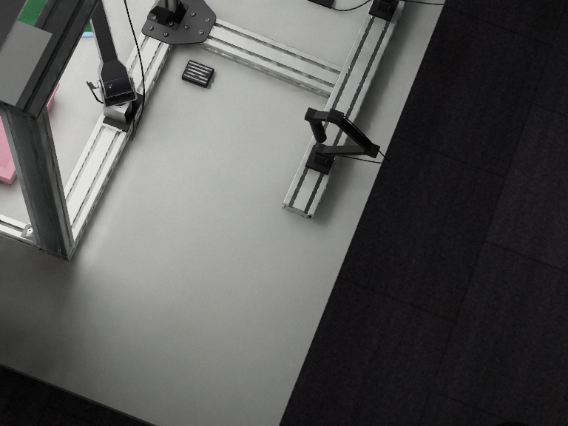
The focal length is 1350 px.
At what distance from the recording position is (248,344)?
313.7 centimetres

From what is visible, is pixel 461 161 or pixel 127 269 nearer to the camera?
pixel 127 269

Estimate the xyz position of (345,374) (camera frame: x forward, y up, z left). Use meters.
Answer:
(3.891, -0.466, -0.178)

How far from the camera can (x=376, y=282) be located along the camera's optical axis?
4.001 metres

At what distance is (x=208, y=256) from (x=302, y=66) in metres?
0.543

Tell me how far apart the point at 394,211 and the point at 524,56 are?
69.8cm

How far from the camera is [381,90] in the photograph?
3.404 metres

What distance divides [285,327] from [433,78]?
4.559 ft

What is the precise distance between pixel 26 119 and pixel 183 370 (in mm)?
853

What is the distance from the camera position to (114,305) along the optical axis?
3.149m

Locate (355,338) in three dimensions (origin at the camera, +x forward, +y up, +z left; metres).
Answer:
(3.933, -0.366, -0.208)

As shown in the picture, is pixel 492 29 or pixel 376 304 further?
pixel 492 29

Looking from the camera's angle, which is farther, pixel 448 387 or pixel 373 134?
pixel 448 387

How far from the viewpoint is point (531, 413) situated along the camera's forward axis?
3886mm

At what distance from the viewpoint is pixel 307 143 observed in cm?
333.5

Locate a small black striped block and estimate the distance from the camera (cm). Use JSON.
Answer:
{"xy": [205, 75], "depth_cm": 336.7}

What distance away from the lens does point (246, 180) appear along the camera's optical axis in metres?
3.289

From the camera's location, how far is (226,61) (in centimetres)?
340.5
